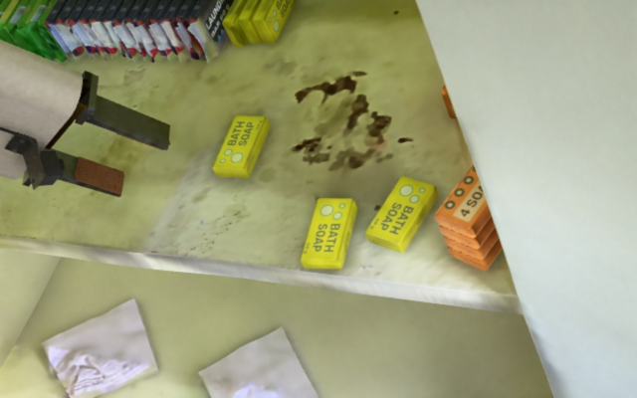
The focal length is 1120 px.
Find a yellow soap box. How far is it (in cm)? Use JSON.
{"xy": [234, 157], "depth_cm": 110.3}
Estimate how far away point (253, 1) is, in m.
1.21
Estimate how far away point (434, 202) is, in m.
1.01
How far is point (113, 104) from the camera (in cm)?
98.5
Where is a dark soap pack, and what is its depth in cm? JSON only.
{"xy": [52, 14], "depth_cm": 127.7}
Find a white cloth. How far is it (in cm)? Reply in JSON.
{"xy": [97, 347], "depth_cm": 161.0}
